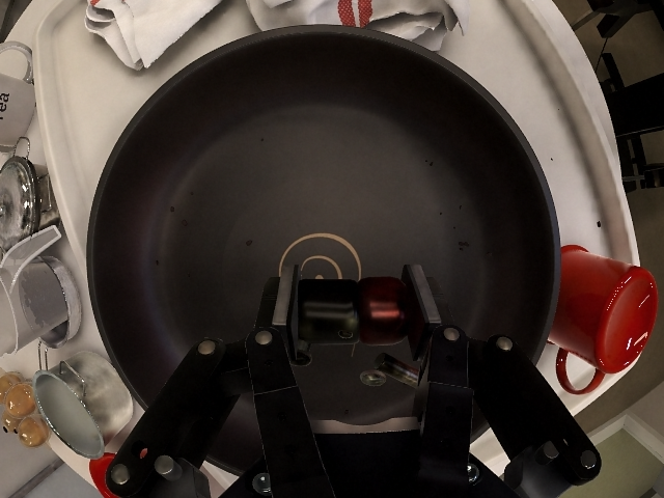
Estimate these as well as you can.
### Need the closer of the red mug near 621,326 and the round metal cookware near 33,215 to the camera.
The closer one is the red mug.

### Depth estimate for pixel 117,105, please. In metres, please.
Depth: 0.205 metres.

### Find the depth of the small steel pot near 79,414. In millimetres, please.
Depth: 227 millimetres.

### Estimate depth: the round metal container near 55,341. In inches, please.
Somewhere near 8.8 inches.

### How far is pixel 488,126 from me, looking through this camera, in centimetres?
16.0 centimetres or so.

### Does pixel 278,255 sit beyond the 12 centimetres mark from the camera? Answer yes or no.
yes

